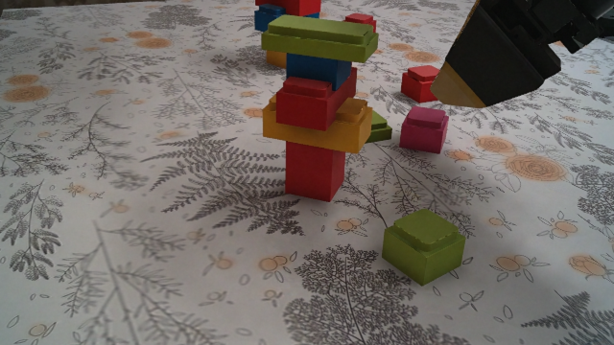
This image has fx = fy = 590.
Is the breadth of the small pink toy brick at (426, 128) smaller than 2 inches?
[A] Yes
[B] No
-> [A]
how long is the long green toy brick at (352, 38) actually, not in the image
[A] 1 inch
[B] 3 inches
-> [B]
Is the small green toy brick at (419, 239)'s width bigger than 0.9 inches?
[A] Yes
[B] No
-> [A]
